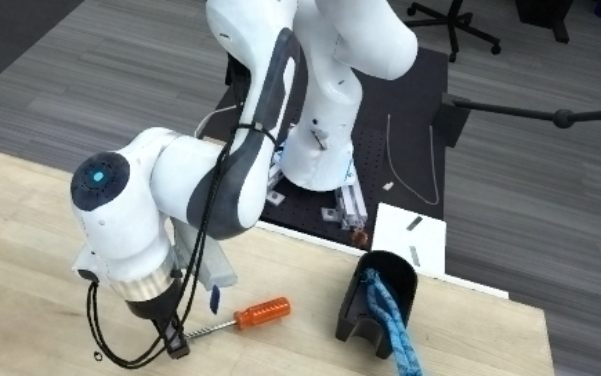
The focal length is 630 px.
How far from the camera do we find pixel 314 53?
3.976 feet

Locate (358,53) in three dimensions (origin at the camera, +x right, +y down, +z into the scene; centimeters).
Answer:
(10.2, -24.2, 114.1)

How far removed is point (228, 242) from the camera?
1.087m

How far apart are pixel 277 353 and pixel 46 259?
0.390 metres

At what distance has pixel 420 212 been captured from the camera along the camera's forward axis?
1482 mm

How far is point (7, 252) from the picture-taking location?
0.962 m

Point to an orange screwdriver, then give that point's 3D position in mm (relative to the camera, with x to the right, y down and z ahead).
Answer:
(257, 317), at (-65, 191, 947)

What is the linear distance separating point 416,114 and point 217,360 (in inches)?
43.69

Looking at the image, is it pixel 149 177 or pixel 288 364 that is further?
pixel 288 364

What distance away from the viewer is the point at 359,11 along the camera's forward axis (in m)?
1.065

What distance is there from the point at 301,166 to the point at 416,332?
1.476 ft

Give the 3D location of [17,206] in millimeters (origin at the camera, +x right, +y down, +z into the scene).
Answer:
(-487, 33, 1039)

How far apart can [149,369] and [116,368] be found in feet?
0.150

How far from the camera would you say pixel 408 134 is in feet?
5.662

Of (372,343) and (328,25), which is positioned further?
(328,25)

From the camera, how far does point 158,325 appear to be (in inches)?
32.48

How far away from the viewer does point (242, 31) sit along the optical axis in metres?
0.731

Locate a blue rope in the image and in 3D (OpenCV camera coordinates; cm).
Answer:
(408, 349), at (14.5, 21.9, 90.4)

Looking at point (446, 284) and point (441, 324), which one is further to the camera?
point (446, 284)
